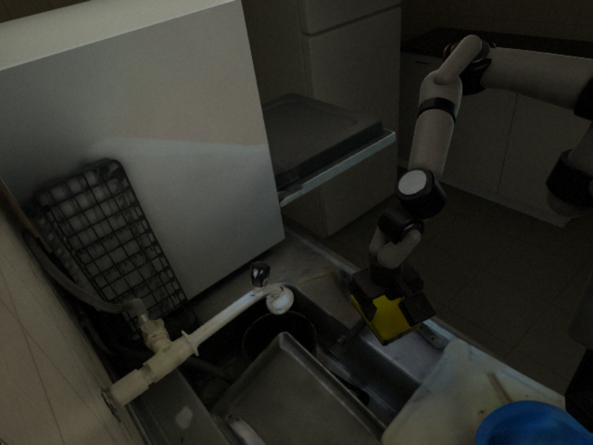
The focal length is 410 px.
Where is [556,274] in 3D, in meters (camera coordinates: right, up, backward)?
(1.344, -0.271, -2.127)

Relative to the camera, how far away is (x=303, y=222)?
8.781 feet

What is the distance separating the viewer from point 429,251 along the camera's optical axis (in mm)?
2381

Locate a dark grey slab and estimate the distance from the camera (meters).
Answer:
(330,138), 1.199 meters

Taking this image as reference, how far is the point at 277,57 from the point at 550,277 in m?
1.79

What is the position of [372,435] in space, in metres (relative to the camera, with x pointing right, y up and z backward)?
(0.145, -0.403, -0.780)

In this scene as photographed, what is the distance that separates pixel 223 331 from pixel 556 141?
207.8 centimetres

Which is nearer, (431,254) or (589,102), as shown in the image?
(589,102)

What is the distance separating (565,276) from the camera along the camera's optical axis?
6.923 ft

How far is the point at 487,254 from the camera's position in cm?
230.5

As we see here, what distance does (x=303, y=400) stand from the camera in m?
0.84

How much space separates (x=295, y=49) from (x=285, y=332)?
147.9 cm

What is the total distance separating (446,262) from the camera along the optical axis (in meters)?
2.29

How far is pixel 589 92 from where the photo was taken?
623 mm

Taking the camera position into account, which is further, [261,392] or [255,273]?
[261,392]

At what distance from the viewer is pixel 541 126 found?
7.233ft

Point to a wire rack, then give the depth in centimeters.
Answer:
[117,171], 73.3 centimeters

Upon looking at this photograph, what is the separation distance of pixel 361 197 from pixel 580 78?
1938 millimetres

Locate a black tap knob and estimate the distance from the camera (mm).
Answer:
[258,276], 594 mm

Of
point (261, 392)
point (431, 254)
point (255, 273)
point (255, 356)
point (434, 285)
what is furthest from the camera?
point (431, 254)
